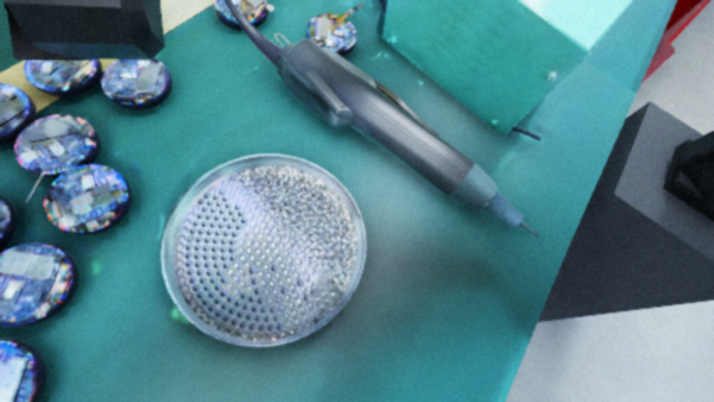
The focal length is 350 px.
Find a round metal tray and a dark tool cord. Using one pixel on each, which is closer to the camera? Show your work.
Round metal tray: pixel (268, 292), depth ≈ 21.0 cm
Dark tool cord: pixel (255, 35), depth ≈ 26.2 cm
Compare the depths: 21.0 < 26.2
Closer to the camera: round metal tray
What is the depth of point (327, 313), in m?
0.21
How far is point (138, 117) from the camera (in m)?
0.25
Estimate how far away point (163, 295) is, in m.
0.21
